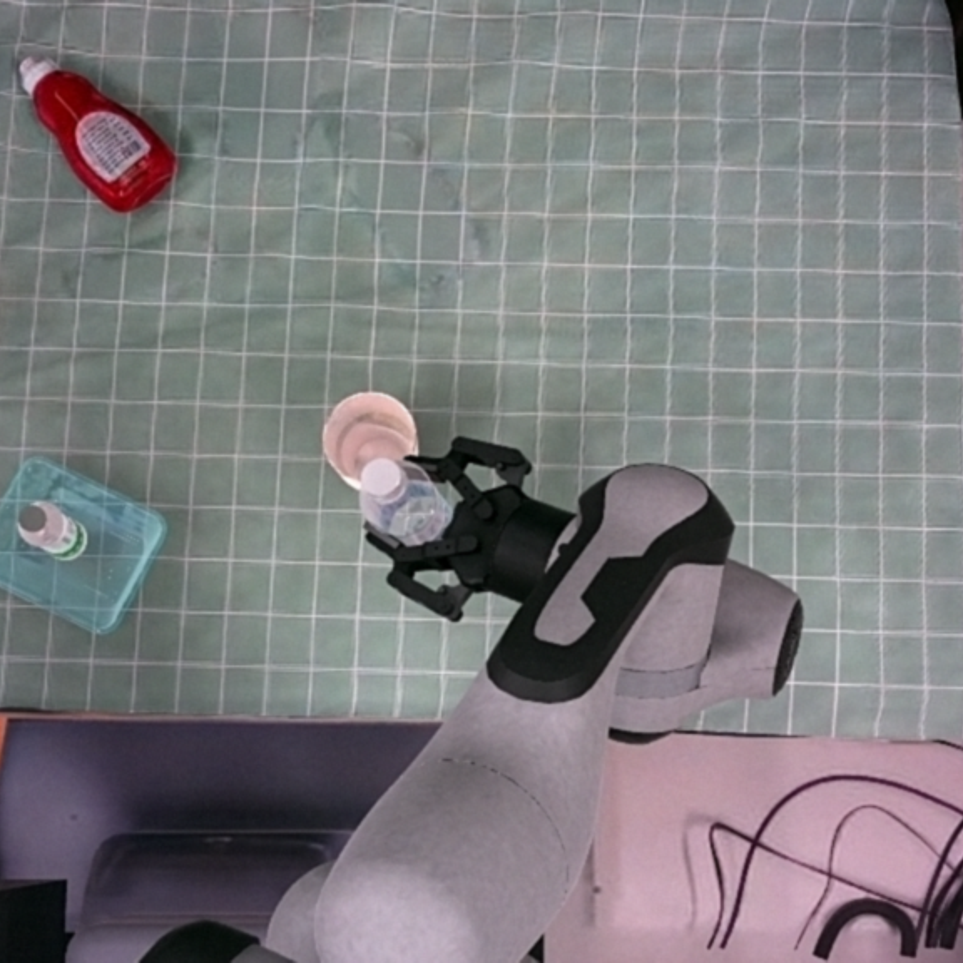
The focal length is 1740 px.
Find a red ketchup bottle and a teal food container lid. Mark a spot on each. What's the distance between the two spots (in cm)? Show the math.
Red ketchup bottle: at (62, 102), depth ≈ 160.2 cm
Teal food container lid: at (81, 592), depth ≈ 151.8 cm
Difference in the image plane ≈ 44.8 cm
Depth difference = 160.2 - 151.8 = 8.4 cm
Straight-line distance = √(difference in the image plane² + depth difference²) = √(44.8² + 8.4²) = 45.6 cm
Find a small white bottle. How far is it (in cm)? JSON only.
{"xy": [44, 534], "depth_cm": 141.7}
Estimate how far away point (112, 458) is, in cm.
159.0
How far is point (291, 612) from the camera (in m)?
1.567
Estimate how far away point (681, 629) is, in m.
1.089
